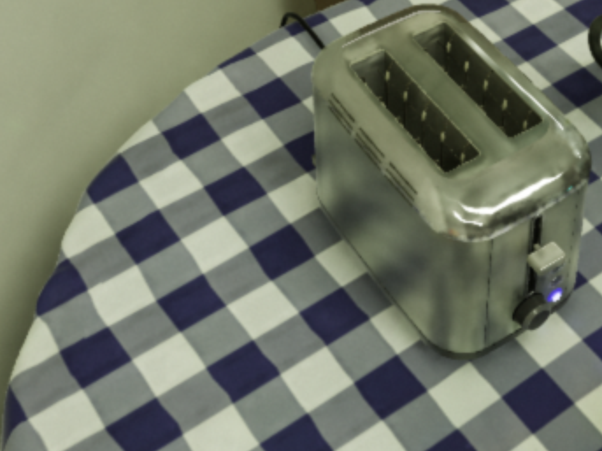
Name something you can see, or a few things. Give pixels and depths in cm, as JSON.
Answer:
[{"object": "silver toaster", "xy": [429, 193], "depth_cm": 73.3}]

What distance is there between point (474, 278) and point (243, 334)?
222mm

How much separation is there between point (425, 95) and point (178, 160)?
30.4 centimetres

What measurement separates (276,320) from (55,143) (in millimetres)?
353

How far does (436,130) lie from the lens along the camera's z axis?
2.633 ft

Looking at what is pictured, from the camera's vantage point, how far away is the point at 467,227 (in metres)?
0.722

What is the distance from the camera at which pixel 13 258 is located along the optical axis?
1.086m

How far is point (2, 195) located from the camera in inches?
40.94

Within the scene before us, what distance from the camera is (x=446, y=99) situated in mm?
778

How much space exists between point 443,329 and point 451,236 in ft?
0.392

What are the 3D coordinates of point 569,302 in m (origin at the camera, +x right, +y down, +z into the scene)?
(0.227, 0.066, 0.882)

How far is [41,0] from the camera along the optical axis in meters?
1.024

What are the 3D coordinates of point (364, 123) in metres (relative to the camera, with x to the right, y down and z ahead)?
(0.047, -0.075, 0.778)

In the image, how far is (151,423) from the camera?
2.802 feet

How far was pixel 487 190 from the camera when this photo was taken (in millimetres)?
727
